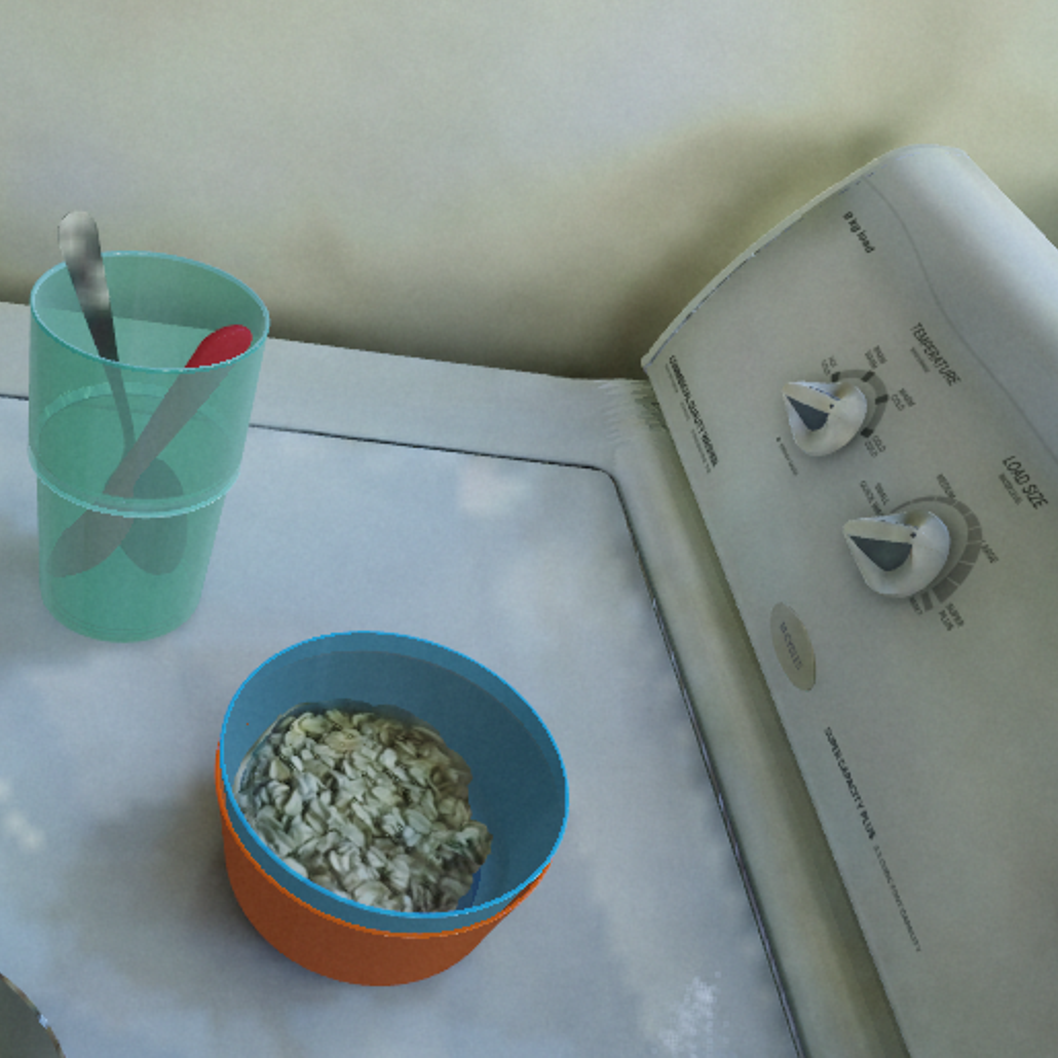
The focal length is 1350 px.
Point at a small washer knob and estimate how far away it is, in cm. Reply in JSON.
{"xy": [882, 565], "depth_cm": 55.1}
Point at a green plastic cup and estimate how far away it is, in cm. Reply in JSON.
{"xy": [120, 485], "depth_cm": 48.6}
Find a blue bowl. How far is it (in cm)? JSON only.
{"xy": [489, 718], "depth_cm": 49.7}
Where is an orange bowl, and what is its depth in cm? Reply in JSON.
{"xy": [391, 958], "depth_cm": 41.9}
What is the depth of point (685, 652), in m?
0.625
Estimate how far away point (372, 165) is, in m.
0.778
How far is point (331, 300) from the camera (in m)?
0.827
